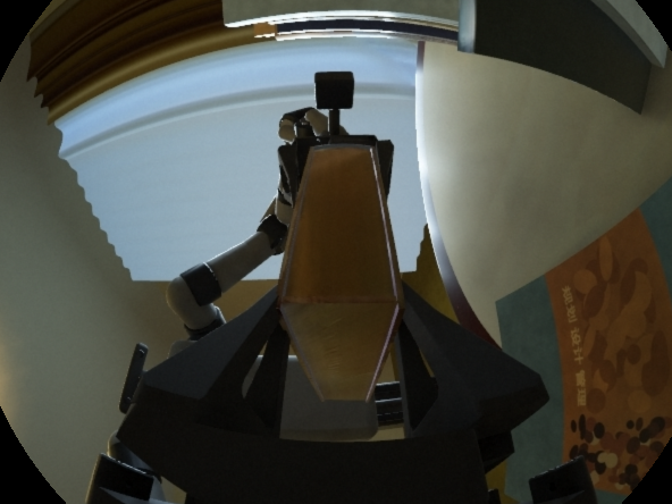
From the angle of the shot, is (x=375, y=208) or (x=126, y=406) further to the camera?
(x=126, y=406)

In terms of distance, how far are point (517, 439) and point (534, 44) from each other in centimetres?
22.9

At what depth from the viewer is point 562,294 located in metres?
0.110

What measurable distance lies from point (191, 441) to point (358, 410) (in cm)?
42.7

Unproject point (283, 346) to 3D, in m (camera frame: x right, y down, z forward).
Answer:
(-0.021, 0.038, 0.098)

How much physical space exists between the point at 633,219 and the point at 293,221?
0.161m

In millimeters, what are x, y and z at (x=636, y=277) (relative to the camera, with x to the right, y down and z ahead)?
(130, 13, 58)

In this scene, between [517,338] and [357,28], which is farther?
[357,28]

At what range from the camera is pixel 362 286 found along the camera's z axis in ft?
0.319

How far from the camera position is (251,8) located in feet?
0.360

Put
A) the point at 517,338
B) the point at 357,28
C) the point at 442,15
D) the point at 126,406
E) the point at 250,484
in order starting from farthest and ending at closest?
1. the point at 126,406
2. the point at 357,28
3. the point at 517,338
4. the point at 442,15
5. the point at 250,484

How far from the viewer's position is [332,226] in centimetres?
12.1

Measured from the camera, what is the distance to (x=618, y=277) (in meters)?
0.070

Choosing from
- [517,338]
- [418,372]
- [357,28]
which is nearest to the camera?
[418,372]

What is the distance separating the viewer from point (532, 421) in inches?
4.52

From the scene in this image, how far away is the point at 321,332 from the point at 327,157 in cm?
11.5

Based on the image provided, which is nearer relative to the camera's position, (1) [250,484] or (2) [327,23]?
(1) [250,484]

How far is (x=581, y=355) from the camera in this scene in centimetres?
8.8

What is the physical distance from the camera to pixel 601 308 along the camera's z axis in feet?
0.261

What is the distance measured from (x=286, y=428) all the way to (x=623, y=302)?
1.494ft

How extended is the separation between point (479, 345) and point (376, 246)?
64 mm

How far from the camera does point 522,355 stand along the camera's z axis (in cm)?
14.2

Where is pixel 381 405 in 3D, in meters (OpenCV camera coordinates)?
(0.096, 0.330, 0.489)
